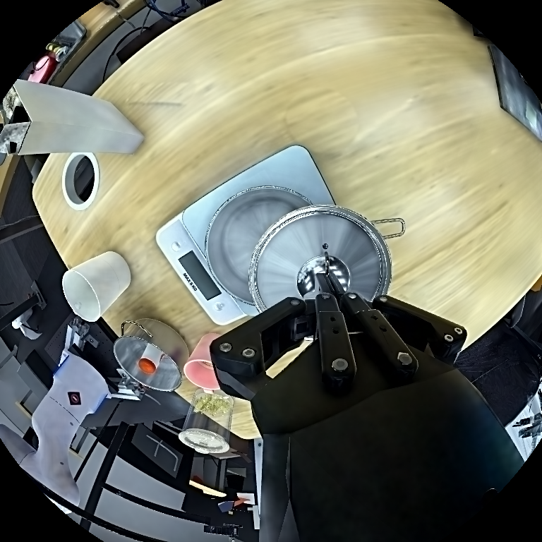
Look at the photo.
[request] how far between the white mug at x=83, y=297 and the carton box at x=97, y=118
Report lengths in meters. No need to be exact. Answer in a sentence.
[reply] From the white mug at x=83, y=297 to the carton box at x=97, y=118 it is 0.23 m.
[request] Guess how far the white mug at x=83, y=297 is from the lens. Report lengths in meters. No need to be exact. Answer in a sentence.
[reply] The picture puts the white mug at x=83, y=297 at a depth of 0.23 m.
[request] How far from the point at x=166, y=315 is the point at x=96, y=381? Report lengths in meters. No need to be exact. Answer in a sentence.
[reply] The point at x=96, y=381 and the point at x=166, y=315 are 0.35 m apart.
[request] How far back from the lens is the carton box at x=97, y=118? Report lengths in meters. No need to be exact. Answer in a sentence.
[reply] From the lens, the carton box at x=97, y=118 is about 0.13 m away.
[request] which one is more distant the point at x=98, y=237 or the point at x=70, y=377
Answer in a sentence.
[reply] Given the point at x=98, y=237 and the point at x=70, y=377, the farther one from the lens is the point at x=70, y=377.
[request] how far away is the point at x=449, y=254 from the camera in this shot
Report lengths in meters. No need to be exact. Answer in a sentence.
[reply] The distance from the camera to the point at x=449, y=254 comes out to 0.26 m.
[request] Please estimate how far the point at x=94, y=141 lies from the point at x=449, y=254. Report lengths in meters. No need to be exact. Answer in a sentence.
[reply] Between the point at x=94, y=141 and the point at x=449, y=254, the distance is 0.46 m.
